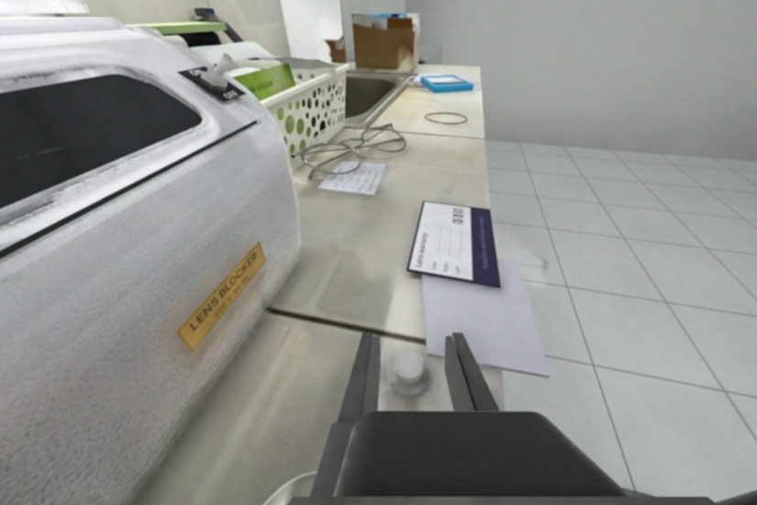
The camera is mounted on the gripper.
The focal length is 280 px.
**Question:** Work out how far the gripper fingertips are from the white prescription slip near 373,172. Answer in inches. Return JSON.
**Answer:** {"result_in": 8.3}

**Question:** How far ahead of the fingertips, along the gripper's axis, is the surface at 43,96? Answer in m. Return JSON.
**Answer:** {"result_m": 0.059}

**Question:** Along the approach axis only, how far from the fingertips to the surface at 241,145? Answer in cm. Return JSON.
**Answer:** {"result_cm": 2.5}

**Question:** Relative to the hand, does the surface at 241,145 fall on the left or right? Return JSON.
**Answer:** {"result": "left"}

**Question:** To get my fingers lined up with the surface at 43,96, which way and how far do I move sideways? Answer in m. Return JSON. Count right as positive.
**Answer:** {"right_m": -0.184}

